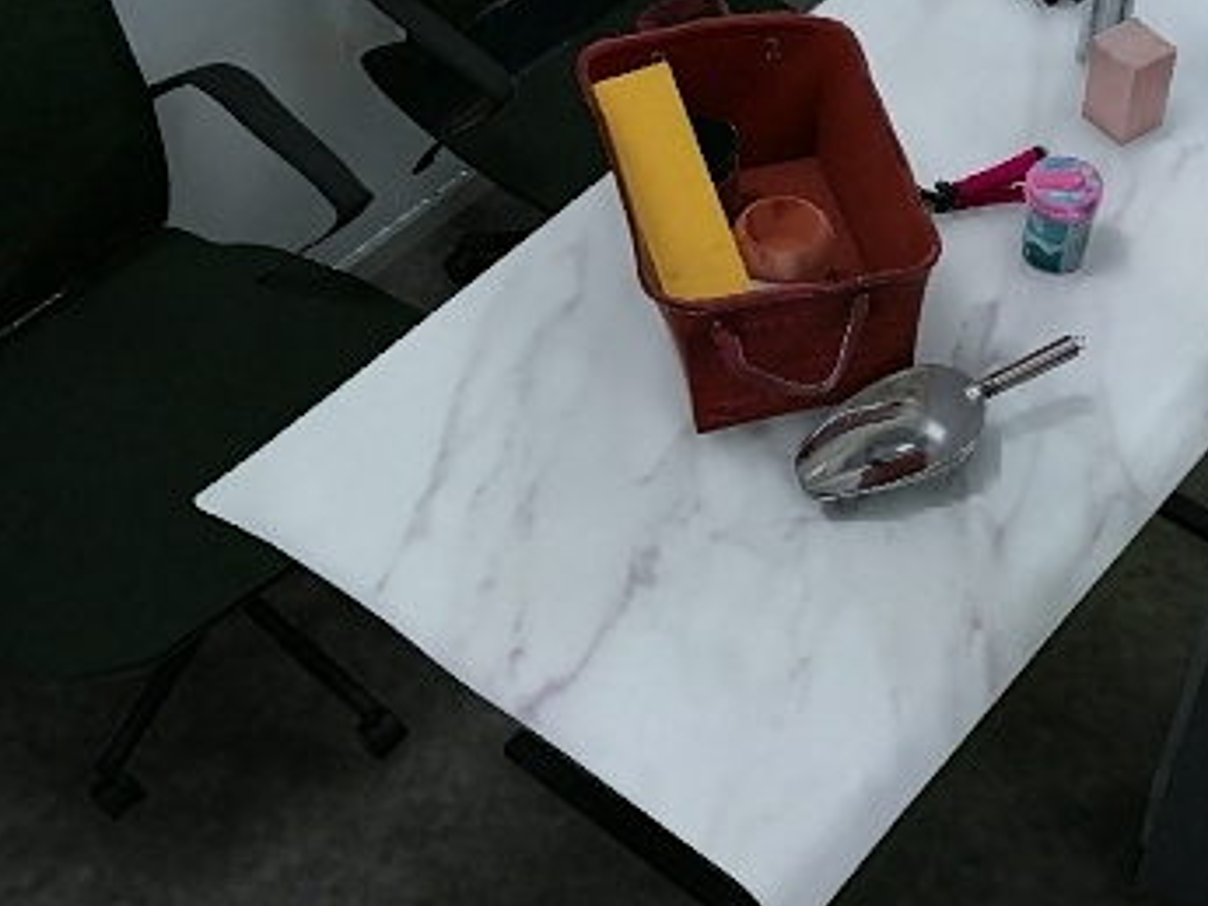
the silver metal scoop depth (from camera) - 1.5 metres
